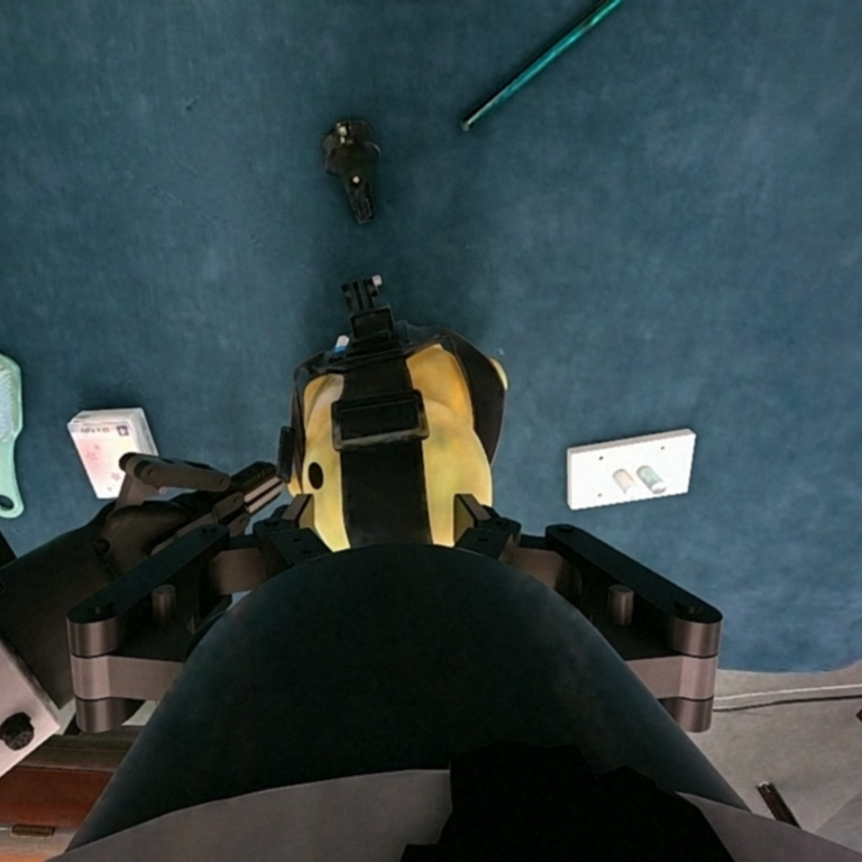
the white flat board est. width (cm) = 5.0
the white flat board end-to-end length (cm) = 10.2
front-most of the black head strap at (396, 494), the green pencil = black head strap
the white flat board depth estimate (cm) = 39.8
